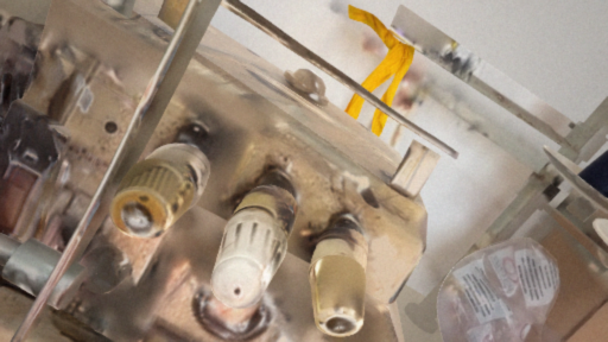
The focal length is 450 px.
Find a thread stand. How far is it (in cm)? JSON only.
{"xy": [586, 134], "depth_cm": 46.3}
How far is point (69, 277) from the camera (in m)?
0.12
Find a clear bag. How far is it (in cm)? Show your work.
Location: (512, 287)
Opposite edges: (439, 289), (559, 289)
Apparent size = 559 - 439 = 120 px
True size: about 12.8 cm
Distance from the camera = focal length * true size / apparent size = 450 * 12.8 / 120 = 48.0 cm
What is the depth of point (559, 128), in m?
0.46
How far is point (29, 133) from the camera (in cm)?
14.8
